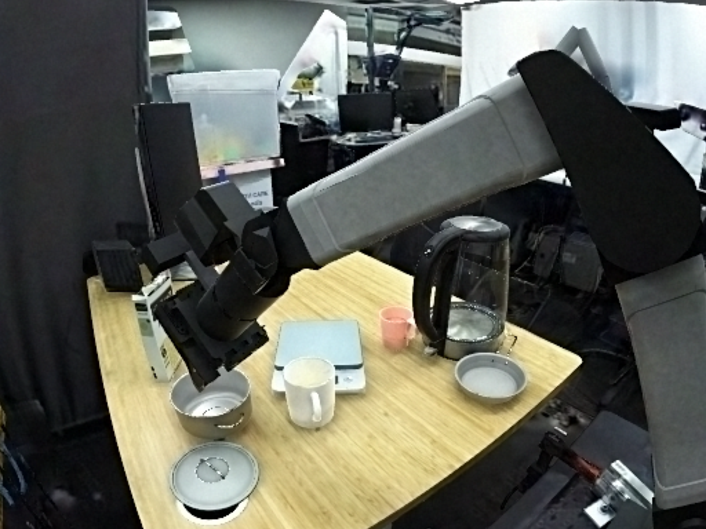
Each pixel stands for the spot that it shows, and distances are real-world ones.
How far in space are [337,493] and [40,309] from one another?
133.8cm

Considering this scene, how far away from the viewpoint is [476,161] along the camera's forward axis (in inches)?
8.84

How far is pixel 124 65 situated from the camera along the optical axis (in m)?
1.155

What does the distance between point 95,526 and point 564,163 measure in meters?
1.609

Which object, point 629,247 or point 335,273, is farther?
point 335,273

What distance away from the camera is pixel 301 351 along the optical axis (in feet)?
2.310

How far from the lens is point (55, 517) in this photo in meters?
1.034

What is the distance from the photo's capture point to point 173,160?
98.7 centimetres

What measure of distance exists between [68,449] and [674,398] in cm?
192.8

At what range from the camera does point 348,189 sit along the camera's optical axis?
0.892 ft

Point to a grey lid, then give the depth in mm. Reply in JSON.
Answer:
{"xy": [217, 462], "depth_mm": 489}

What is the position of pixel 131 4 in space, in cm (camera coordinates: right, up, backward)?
(-73.8, 88.6, -109.1)

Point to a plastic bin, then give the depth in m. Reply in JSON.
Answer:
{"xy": [230, 135], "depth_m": 1.520}

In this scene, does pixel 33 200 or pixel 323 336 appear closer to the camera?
pixel 323 336

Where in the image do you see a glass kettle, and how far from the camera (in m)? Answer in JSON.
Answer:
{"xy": [470, 317], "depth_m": 0.680}

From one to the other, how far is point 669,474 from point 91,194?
1.550m

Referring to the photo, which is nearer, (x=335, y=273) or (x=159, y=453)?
(x=159, y=453)

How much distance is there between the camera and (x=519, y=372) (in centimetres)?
65.0

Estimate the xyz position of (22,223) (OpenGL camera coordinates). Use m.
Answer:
(-1.107, 0.138, -1.099)

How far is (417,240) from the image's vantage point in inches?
65.66
